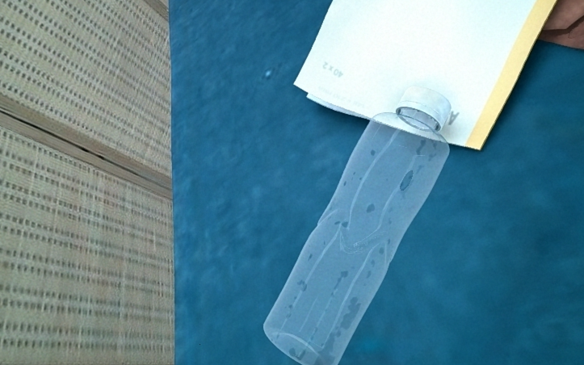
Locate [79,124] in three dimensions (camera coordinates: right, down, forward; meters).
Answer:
(-0.500, -0.136, 0.879)

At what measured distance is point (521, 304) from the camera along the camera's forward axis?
20.6cm

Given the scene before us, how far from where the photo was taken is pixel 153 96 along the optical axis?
104.2 centimetres

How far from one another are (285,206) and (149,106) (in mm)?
843

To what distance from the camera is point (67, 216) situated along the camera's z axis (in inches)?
31.81

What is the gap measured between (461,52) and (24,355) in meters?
0.823

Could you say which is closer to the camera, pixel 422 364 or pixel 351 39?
pixel 422 364

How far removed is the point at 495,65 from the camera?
25.2cm

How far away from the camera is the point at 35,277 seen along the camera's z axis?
2.361 ft

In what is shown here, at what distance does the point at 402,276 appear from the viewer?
0.803ft

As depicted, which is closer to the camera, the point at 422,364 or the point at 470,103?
the point at 422,364

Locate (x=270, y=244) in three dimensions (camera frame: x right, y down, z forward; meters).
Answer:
(-0.017, 0.051, 0.311)

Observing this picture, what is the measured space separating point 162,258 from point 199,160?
2.225ft

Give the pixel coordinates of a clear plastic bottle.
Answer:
(311, 324)

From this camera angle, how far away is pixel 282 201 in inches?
12.67

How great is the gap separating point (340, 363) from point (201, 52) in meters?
0.405

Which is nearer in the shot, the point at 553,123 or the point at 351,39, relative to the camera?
the point at 553,123

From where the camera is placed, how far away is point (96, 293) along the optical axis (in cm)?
81.4
